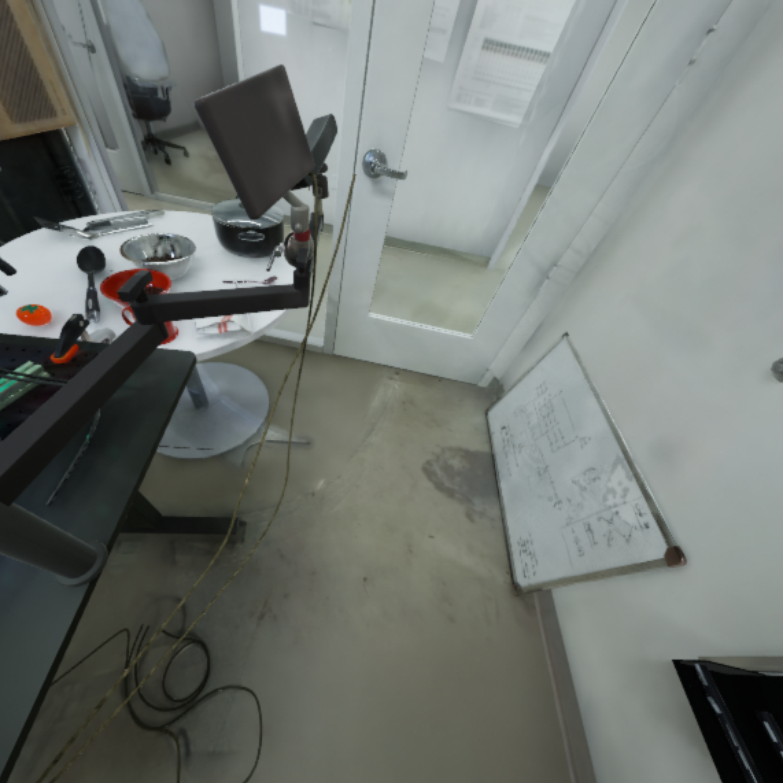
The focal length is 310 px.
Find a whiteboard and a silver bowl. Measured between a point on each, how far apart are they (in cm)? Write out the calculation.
Whiteboard: pixel (593, 498), depth: about 97.5 cm
Silver bowl: pixel (135, 246), depth: about 92.8 cm
Difference across the image: about 163.0 cm
Depth difference = 97.5 - 92.8 = 4.7 cm
Total distance = sqrt(difference across the image^2 + depth difference^2) = sqrt(163.0^2 + 4.7^2) = 163.1 cm
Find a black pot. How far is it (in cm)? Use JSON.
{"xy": [255, 244], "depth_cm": 104.6}
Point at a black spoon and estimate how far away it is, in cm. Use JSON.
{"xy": [96, 265], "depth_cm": 92.3}
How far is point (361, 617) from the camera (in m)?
1.05
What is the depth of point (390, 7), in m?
0.88
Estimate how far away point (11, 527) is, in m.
0.25
